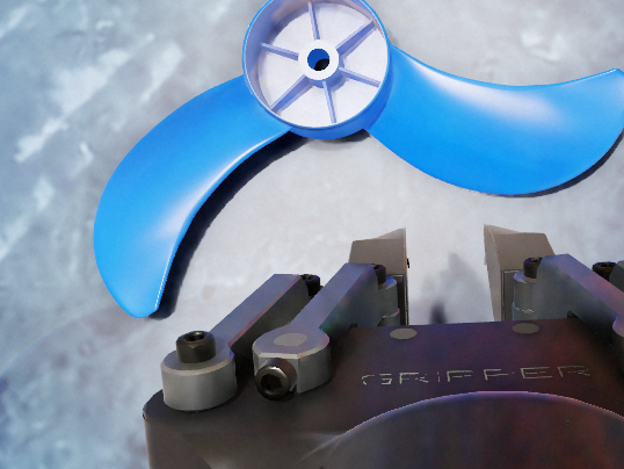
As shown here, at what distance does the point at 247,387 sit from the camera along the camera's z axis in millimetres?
126

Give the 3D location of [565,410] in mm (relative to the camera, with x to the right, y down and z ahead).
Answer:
(26, 18, 88)

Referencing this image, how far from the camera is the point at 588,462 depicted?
78 mm

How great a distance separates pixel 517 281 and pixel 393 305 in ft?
0.080

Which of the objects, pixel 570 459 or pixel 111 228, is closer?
pixel 570 459

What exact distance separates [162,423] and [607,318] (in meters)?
0.066

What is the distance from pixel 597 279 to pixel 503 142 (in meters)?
0.147

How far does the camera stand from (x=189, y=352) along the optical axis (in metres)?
0.119

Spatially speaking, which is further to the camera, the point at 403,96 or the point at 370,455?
the point at 403,96

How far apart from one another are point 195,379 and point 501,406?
1.83 inches

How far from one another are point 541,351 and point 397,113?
172mm

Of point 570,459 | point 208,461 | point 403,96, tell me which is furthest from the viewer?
point 403,96

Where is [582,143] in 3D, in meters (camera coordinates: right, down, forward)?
(0.090, -0.030, 0.274)

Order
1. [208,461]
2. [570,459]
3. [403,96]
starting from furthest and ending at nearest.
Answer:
[403,96]
[208,461]
[570,459]

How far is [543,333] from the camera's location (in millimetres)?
135

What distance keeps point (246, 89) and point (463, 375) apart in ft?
0.645

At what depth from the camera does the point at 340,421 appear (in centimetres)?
11.3

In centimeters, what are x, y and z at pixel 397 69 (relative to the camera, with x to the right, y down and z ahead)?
(2.9, -5.6, 28.5)

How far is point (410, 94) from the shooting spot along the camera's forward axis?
286 millimetres

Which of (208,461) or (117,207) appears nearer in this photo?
(208,461)

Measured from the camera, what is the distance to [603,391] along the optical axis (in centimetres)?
11.4

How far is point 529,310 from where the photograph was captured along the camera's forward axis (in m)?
0.162

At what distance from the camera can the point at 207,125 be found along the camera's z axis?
0.299 meters
